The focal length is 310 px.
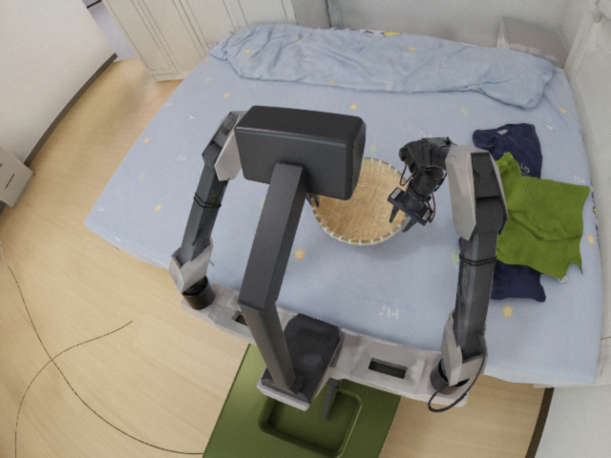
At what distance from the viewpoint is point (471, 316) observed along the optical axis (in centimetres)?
47.7

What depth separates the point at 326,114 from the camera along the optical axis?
355mm

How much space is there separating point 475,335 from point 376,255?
1.319ft

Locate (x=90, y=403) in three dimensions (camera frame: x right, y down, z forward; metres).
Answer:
(-1.153, 0.933, 1.224)

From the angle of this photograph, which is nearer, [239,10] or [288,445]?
[288,445]

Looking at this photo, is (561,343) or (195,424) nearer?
(561,343)

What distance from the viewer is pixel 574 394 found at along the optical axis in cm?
69.9

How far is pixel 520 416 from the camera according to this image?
87.9cm

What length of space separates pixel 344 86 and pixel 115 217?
1.093 m

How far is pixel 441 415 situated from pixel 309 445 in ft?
1.713

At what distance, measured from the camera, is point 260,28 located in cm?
156.2

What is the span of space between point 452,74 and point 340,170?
1136 millimetres

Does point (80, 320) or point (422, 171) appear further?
point (80, 320)

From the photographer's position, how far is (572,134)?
908 millimetres

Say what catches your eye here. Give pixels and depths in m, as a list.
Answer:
- light blue quilt (289, 55): 1.361 m

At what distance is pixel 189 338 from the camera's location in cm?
131.3

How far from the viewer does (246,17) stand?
1595 mm

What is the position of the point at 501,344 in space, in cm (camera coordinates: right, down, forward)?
(51.2, 30.3, 67.2)
